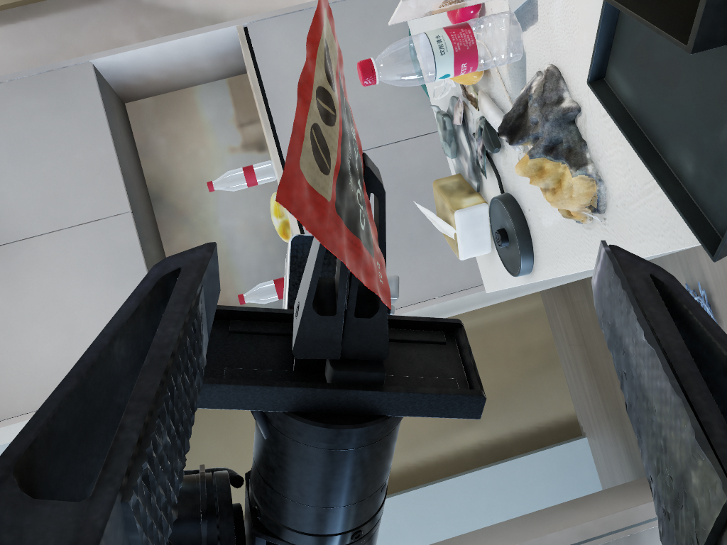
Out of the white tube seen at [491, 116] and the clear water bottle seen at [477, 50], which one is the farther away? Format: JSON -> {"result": "white tube"}
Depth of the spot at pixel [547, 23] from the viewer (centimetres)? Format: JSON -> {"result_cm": 84.6}
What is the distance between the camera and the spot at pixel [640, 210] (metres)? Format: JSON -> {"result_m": 0.750}
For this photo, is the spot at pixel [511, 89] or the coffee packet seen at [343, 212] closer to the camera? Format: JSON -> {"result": "coffee packet seen at [343, 212]"}
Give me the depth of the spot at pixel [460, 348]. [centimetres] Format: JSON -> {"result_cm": 29.0}
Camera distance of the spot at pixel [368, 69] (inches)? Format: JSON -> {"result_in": 35.9}
